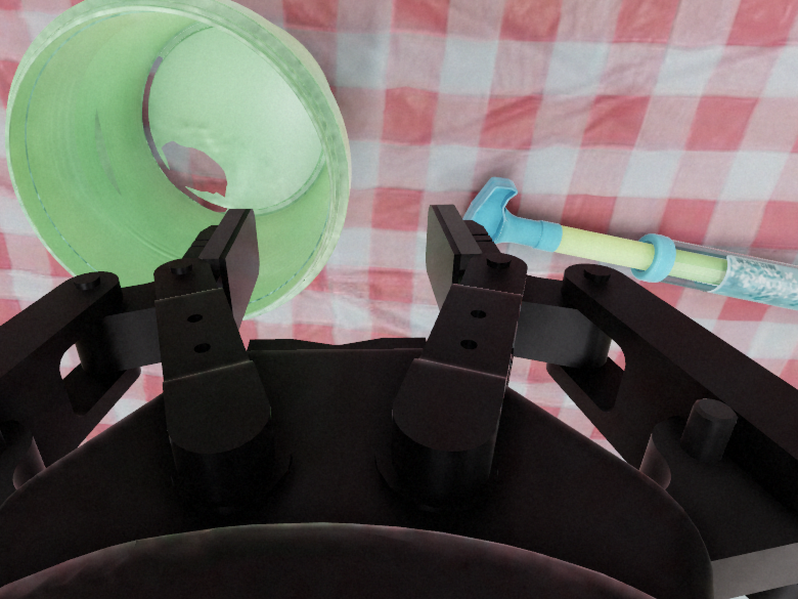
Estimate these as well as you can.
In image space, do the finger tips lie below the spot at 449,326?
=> No.
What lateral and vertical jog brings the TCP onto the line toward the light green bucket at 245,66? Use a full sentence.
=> Pointing the fingers straight at the light green bucket calls for a shift of 5.8 cm to the left and 3.2 cm up.
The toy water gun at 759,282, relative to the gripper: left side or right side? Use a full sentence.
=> To center on the toy water gun, the arm must translate right.
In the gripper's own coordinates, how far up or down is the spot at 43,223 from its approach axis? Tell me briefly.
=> Move the gripper 2.4 cm down.
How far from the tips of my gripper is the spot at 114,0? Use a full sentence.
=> The distance from the fingertips to the spot at 114,0 is 12.9 cm.
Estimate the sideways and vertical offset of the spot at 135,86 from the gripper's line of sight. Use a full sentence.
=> You point straight at the spot at 135,86 after moving 12.2 cm to the left and 2.1 cm up.
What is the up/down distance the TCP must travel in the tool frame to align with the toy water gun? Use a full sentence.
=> Seen from the wrist camera, the toy water gun sits off the gripper axis vertically, at 8.7 cm down.
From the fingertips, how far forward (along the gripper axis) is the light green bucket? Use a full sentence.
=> The gripper's remaining advance to be level with the light green bucket is 18.0 cm.
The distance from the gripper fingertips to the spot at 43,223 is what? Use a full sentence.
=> The spot at 43,223 is located 15.4 cm from the end effector's fingertips.
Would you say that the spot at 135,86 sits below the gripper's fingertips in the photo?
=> No.
